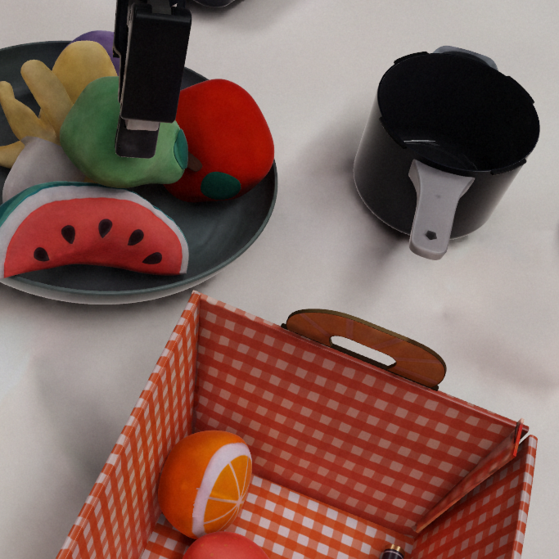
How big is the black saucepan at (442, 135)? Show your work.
Actual span ≈ 14.5 cm
Edge pixels: (386, 223), (492, 60)
Apparent span = √((492 - 386)² + (223 - 60)²) = 194 px
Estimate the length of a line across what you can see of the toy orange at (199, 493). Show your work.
Actual span ≈ 5.3 cm
Edge pixels: (186, 535), (221, 430)
Apparent span = √((221 - 186)² + (535 - 430)²) = 111 px
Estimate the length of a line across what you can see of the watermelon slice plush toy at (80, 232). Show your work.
Actual span ≈ 4.9 cm
Edge pixels: (79, 181), (82, 264)
Apparent span = √((82 - 79)² + (264 - 181)²) = 83 px
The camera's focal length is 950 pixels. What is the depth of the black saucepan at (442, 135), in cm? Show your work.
Depth = focal length · actual span / apparent span = 950 · 14.5 / 194 = 71.0 cm
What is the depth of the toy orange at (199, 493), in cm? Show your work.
Depth = focal length · actual span / apparent span = 950 · 5.3 / 111 = 45.4 cm
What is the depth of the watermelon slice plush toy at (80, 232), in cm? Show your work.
Depth = focal length · actual span / apparent span = 950 · 4.9 / 83 = 56.1 cm
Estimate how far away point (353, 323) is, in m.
0.436
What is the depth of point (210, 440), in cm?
46.5
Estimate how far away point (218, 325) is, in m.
0.477
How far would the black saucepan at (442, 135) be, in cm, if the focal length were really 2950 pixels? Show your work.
Depth = focal length · actual span / apparent span = 2950 · 14.5 / 194 = 220.5 cm
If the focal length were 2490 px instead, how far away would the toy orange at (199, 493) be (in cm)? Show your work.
Depth = focal length · actual span / apparent span = 2490 · 5.3 / 111 = 118.9 cm
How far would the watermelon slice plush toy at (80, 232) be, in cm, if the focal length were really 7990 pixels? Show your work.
Depth = focal length · actual span / apparent span = 7990 · 4.9 / 83 = 471.7 cm
